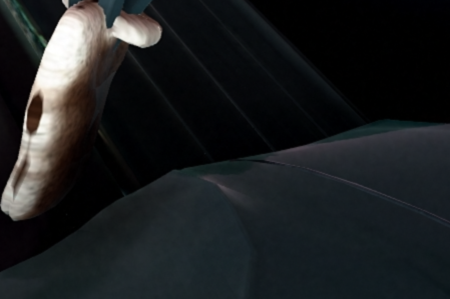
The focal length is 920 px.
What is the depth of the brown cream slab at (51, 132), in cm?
36.8
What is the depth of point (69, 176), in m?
0.38
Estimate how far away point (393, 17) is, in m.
0.88
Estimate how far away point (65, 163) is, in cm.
36.7
